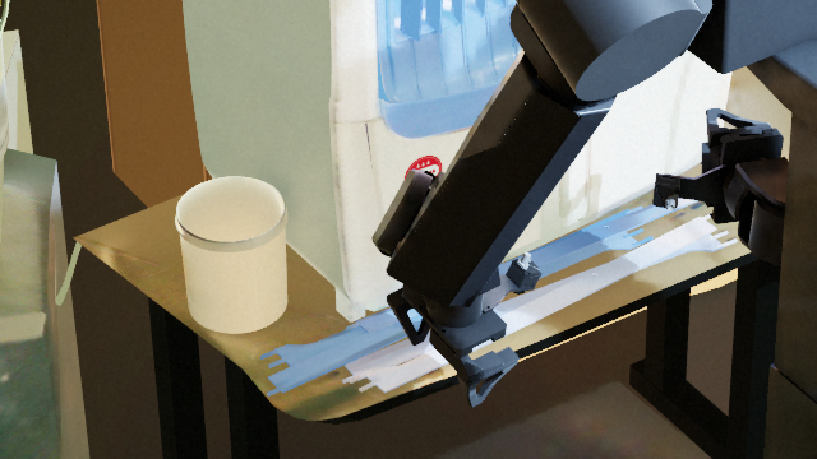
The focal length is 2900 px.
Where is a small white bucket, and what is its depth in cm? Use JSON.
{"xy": [215, 218], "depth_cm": 316.4}
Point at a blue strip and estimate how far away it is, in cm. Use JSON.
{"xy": [298, 375], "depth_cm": 306.5}
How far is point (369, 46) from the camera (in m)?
2.919
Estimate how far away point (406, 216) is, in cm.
258.7
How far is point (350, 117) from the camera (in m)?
2.964
